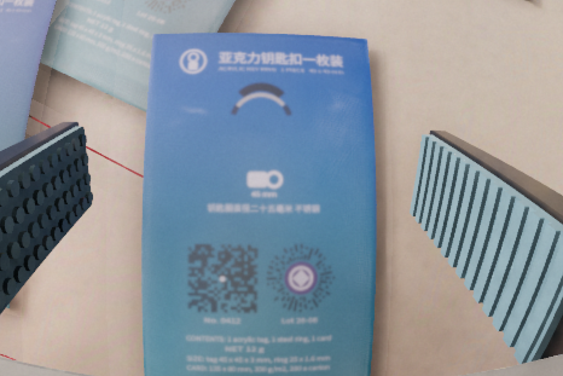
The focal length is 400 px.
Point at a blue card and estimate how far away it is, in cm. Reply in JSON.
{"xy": [271, 227], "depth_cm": 13.1}
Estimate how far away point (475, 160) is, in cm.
7.3
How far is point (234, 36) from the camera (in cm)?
13.8
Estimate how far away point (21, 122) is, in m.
0.14
